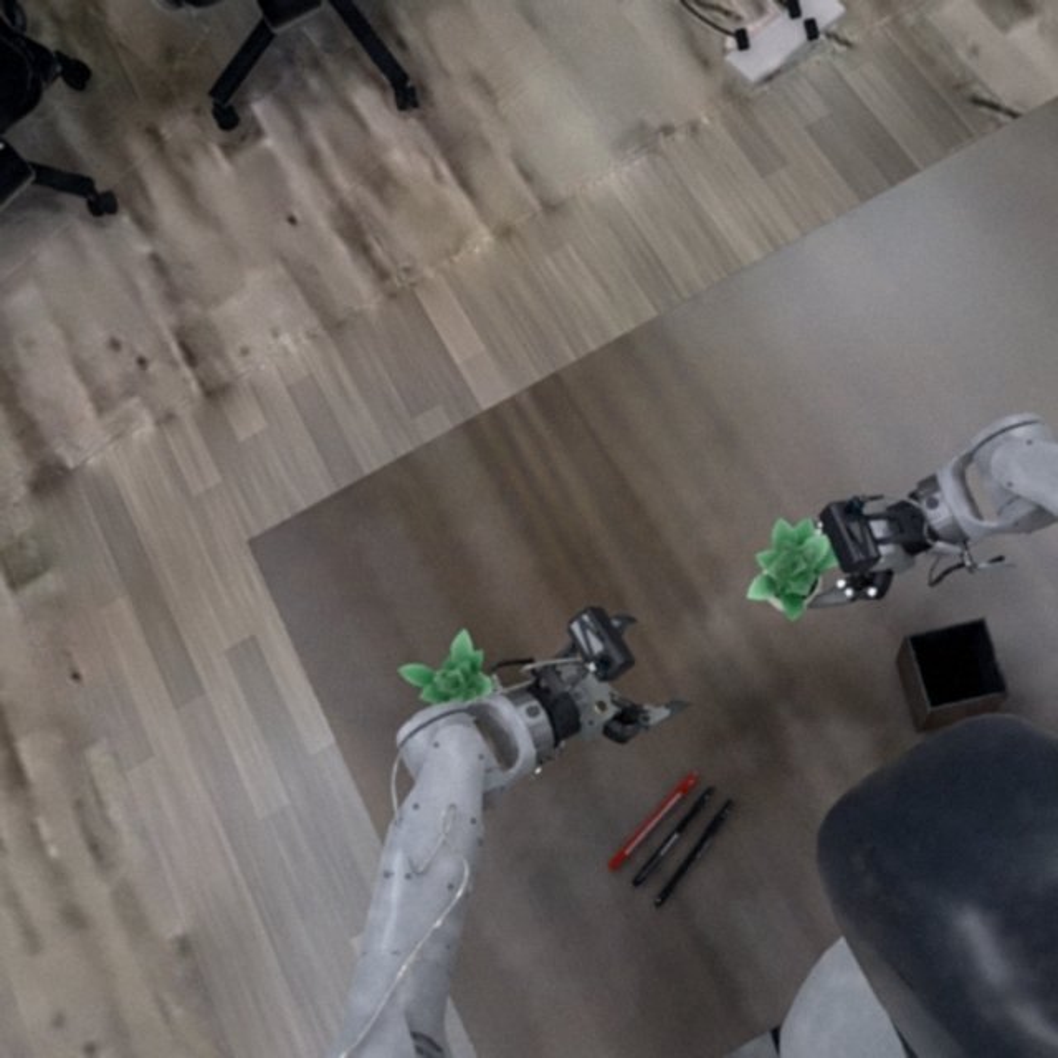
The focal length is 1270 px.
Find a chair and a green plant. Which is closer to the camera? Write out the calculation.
Chair: pixel (295, 12), depth ≈ 242.4 cm
Green plant: pixel (809, 559), depth ≈ 129.0 cm
Compare the depths: 129.0 < 242.4
Answer: green plant
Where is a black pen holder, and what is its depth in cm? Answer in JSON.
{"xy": [953, 670], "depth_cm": 144.6}
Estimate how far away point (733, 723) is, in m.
1.47
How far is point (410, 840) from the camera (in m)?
1.11
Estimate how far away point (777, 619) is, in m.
1.50
